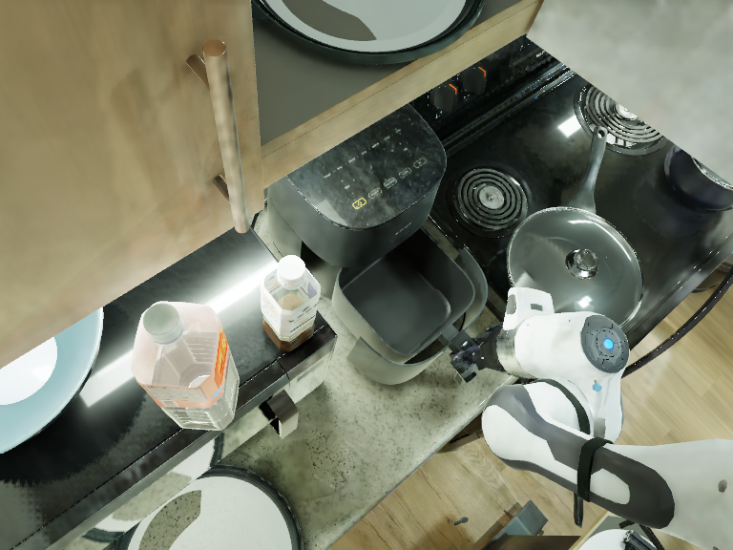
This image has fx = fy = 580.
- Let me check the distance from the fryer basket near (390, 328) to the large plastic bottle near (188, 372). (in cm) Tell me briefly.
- 62.6 cm
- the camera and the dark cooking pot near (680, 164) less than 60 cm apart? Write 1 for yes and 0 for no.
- 0
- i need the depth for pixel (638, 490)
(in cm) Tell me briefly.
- I'd say 54.8 cm.
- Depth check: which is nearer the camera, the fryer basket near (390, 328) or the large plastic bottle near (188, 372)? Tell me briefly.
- I'd say the large plastic bottle.
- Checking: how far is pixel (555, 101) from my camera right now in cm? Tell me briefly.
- It's about 136.0 cm away.
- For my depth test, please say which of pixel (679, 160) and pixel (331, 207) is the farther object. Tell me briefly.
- Pixel (679, 160), I'd say.
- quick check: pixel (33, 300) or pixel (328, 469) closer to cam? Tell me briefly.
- Pixel (33, 300).
